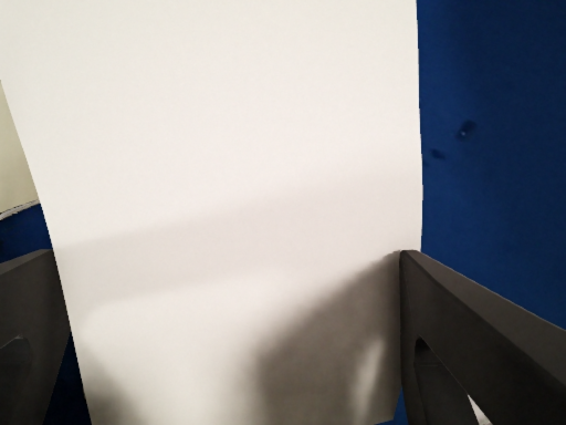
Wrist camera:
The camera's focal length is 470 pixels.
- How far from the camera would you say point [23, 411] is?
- 6.8cm
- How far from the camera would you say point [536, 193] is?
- 19.9cm
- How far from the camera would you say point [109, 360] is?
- 7.6cm
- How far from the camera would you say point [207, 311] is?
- 7.7cm
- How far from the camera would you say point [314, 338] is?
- 7.7cm
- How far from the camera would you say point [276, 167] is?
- 7.9cm
